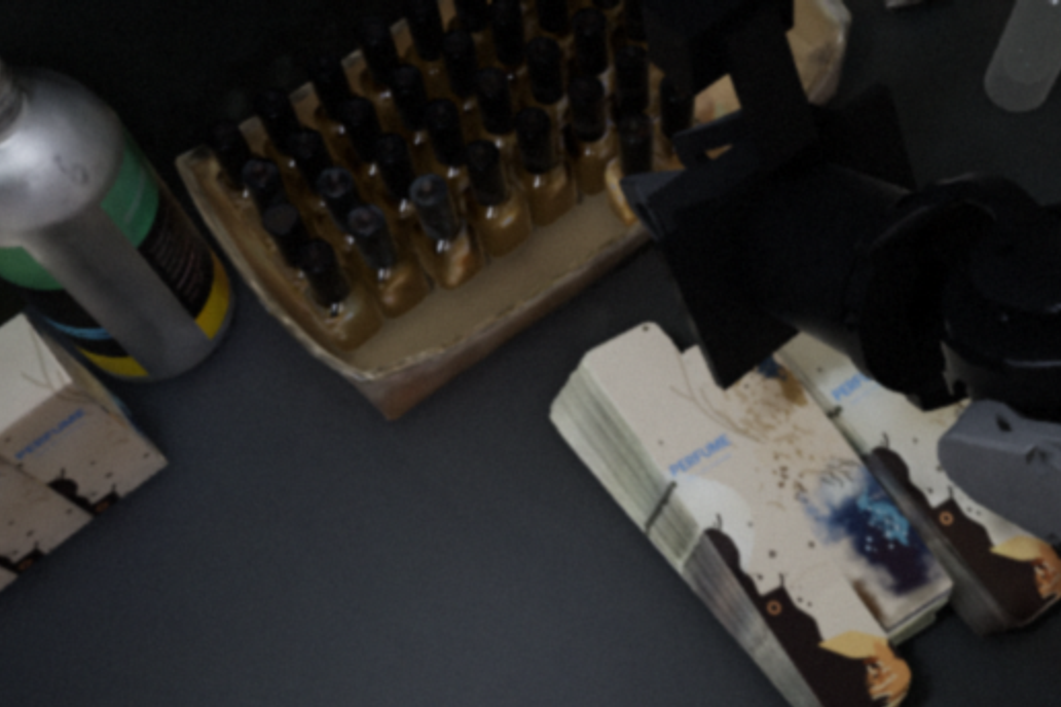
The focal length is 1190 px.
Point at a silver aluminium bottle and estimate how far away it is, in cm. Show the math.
Pixel: (118, 233)
Endpoints: (15, 291), (147, 159)
Apparent span = √((147 − 15)² + (291 − 159)²) = 187 px
Actual span ≈ 7.0 cm
Depth = focal length × actual span ÷ apparent span = 1190 × 7.0 ÷ 187 = 44.5 cm
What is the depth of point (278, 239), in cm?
48.3
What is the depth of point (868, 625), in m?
0.444
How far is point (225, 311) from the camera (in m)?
0.527
